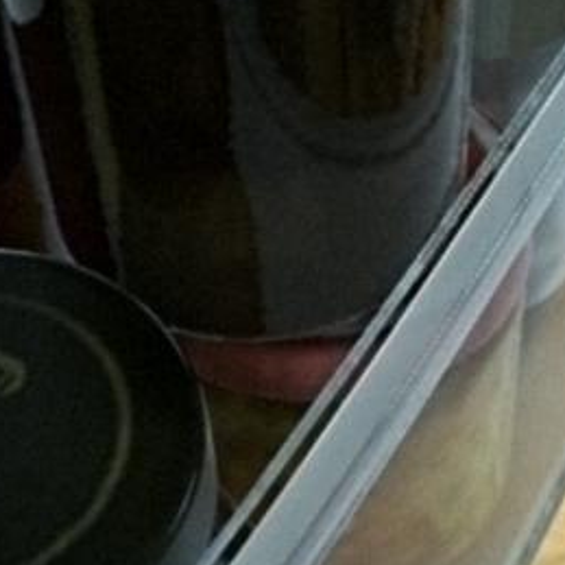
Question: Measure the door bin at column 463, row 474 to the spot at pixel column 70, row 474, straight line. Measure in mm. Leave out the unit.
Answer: 61

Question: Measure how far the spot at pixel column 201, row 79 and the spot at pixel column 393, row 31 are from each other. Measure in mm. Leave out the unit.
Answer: 22

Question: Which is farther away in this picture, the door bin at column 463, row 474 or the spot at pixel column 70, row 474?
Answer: door bin at column 463, row 474

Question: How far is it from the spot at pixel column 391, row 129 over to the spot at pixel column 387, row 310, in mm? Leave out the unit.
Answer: 21

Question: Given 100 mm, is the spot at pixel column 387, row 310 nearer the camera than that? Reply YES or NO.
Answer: NO.

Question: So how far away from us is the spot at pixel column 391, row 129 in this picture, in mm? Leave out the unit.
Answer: 184

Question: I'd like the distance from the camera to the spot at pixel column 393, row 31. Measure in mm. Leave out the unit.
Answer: 174

